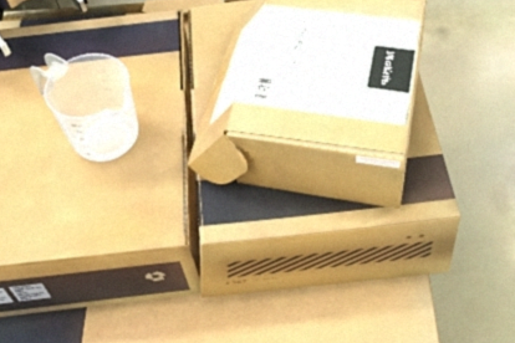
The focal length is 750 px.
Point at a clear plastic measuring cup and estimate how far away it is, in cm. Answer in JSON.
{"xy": [105, 105], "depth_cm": 78.6}
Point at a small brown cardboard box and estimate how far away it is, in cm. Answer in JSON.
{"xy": [336, 55], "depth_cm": 70.4}
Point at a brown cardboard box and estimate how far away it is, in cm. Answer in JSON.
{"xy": [253, 255], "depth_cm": 70.5}
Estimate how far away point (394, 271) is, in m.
0.752
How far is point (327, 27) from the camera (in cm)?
72.8
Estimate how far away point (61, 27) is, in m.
0.885
